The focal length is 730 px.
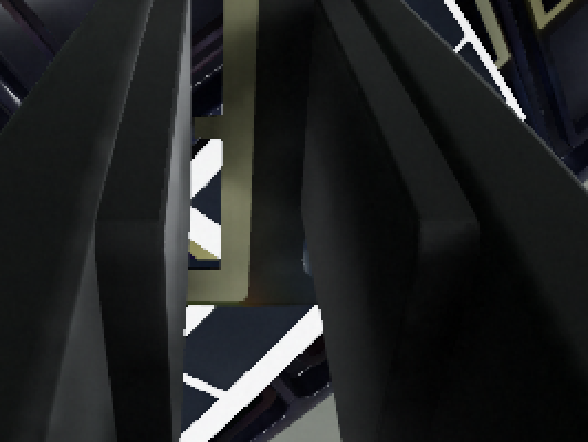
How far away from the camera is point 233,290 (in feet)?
0.259

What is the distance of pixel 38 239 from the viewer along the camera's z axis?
0.092 feet

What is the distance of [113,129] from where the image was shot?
37 millimetres

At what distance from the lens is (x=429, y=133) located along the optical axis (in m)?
0.040

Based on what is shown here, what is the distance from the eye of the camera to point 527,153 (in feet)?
0.121

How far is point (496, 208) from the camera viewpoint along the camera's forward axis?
0.106 feet

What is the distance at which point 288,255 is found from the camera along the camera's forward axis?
7.7 centimetres

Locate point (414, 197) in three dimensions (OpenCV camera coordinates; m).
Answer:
(0.006, -0.001, 0.034)

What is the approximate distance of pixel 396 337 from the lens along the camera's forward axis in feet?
0.116

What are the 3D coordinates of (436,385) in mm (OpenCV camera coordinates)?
(7, 9, 37)

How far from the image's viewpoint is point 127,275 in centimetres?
3.1

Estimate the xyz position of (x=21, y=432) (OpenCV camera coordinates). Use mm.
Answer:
(-8, 6, 20)
